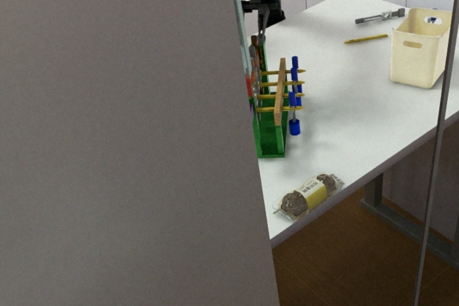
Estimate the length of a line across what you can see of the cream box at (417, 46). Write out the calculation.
Actual span: about 16.8 cm
Opposite edges: (413, 85), (423, 8)
Span in pixels = sqrt((423 - 413)^2 + (85 - 8)^2) = 78 px
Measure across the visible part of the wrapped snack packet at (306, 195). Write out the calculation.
Actual span: about 4.4 cm
Opposite edges: (300, 186), (315, 208)
Span in pixels = sqrt((315 - 300)^2 + (208 - 186)^2) = 27 px
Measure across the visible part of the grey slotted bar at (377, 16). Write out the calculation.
Actual span: about 13.6 cm
Opposite edges: (355, 21), (405, 11)
Span in pixels = sqrt((405 - 355)^2 + (21 - 11)^2) = 51 px
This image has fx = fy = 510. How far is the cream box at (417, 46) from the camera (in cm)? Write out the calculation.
Depth = focal length * actual span / span in pixels = 510 * 16.8 / 78 = 109.8 cm
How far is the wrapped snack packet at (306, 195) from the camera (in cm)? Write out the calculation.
Depth = focal length * actual span / span in pixels = 510 * 4.4 / 27 = 83.1 cm
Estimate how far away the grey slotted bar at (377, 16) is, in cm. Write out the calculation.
Depth = focal length * actual span / span in pixels = 510 * 13.6 / 51 = 136.0 cm
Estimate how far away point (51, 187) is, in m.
0.521
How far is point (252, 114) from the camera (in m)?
0.886
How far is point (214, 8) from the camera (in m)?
0.543
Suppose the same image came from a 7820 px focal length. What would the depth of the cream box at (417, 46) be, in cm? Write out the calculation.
Depth = focal length * actual span / span in pixels = 7820 * 16.8 / 78 = 1684.3 cm
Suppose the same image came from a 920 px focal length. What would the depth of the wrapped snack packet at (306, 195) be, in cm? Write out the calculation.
Depth = focal length * actual span / span in pixels = 920 * 4.4 / 27 = 149.9 cm
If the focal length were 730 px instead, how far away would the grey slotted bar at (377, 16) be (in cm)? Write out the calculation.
Depth = focal length * actual span / span in pixels = 730 * 13.6 / 51 = 194.7 cm
